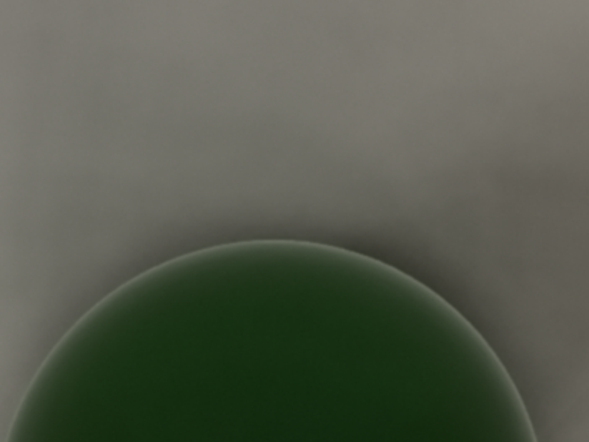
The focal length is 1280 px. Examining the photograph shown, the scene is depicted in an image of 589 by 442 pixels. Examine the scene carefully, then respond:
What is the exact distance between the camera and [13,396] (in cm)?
13.0

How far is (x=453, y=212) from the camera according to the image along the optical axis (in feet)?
0.402

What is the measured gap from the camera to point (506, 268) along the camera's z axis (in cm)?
12.3

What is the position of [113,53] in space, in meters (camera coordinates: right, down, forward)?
(-0.017, -0.015, 0.122)

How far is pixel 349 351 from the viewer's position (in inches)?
3.54

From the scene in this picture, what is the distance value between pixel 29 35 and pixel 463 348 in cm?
5.3

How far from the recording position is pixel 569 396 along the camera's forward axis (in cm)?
12.5

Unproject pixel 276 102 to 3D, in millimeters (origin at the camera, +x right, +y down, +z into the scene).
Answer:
(-2, -11, 122)

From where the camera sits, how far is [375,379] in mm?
89

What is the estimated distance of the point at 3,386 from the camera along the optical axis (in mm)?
130

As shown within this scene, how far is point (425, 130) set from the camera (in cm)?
12.1

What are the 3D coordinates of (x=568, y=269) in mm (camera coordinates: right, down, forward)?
(27, 5, 123)

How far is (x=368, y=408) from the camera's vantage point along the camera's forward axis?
0.088 meters
